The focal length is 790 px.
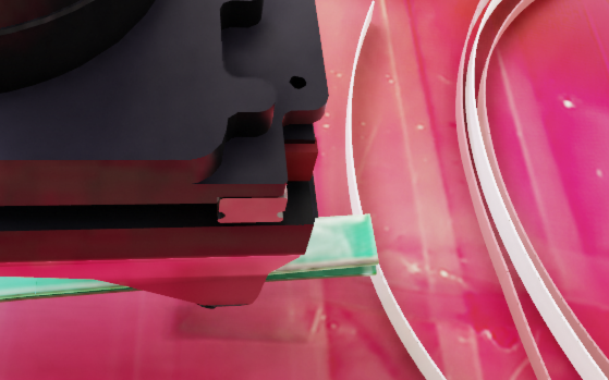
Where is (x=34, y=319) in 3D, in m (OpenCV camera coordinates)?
(-0.069, 0.033, 0.206)

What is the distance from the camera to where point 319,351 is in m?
0.21

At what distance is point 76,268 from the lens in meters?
0.14

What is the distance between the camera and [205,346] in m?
0.20

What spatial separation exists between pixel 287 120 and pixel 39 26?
0.04 meters

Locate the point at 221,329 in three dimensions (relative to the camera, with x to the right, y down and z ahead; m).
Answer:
(-0.022, 0.037, 0.209)

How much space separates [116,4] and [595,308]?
17.2 centimetres

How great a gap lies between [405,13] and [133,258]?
0.19m

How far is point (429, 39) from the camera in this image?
28.1 centimetres

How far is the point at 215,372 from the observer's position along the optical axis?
201 millimetres

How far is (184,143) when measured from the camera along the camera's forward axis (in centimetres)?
9.7

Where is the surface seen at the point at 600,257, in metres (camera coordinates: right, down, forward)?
(0.088, 0.020, 0.232)

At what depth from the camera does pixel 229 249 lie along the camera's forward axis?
123 millimetres

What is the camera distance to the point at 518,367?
209mm

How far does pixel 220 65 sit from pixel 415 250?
0.444 ft

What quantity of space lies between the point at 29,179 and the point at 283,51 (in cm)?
4.0

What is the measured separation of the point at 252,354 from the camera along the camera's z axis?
0.673 feet
